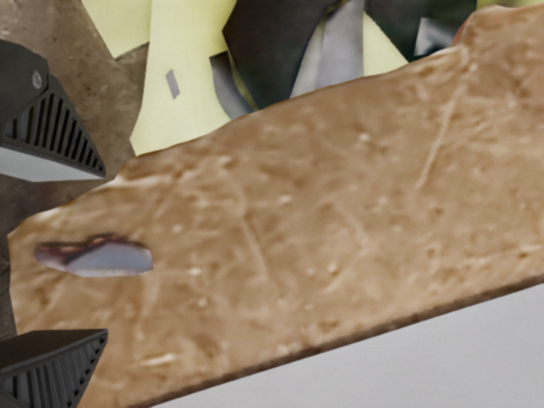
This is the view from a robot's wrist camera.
farther from lens, the grey snippet @ (172, 81) or the spot at (349, 323):
the grey snippet @ (172, 81)
the spot at (68, 42) observed depth:
1025 mm
the spot at (422, 144) to the grey snippet @ (172, 81) straight line:
734 mm
the spot at (313, 107) camera range:
269 mm
closest between the spot at (488, 286) and the spot at (65, 177):
the spot at (65, 177)
estimated depth of the spot at (422, 144):
268 mm
